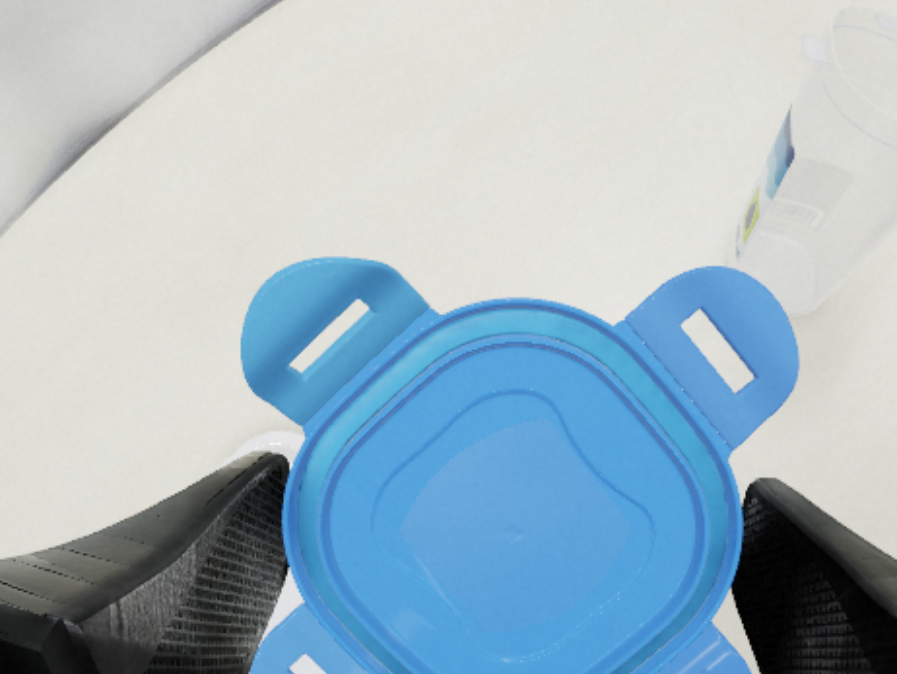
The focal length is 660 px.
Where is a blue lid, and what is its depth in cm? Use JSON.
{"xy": [519, 548], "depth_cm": 12.3}
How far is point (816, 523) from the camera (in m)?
0.099
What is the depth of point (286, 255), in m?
0.355
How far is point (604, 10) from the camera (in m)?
0.433
